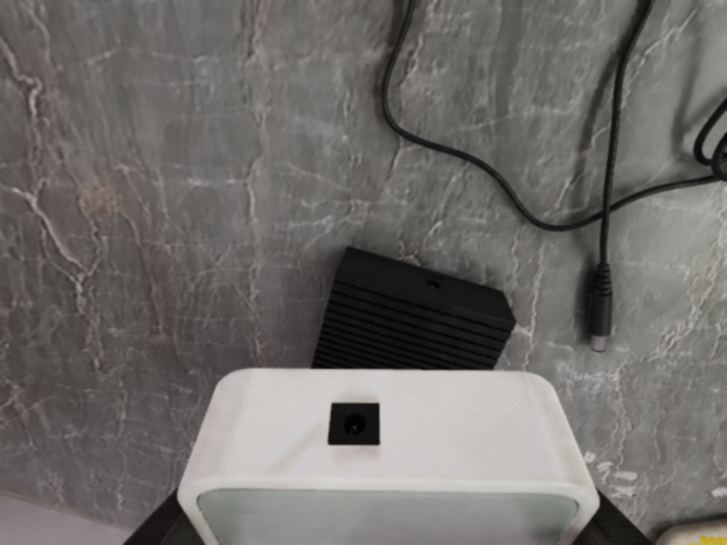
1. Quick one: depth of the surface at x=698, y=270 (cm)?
About 15.9 centimeters
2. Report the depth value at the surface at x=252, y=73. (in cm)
About 14.9 centimeters
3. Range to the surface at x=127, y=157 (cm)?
About 16.7 centimeters
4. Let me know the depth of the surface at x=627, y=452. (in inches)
About 7.8 inches
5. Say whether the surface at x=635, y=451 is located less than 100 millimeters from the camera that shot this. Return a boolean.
False
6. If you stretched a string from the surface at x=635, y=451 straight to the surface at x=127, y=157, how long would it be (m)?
About 0.261 meters
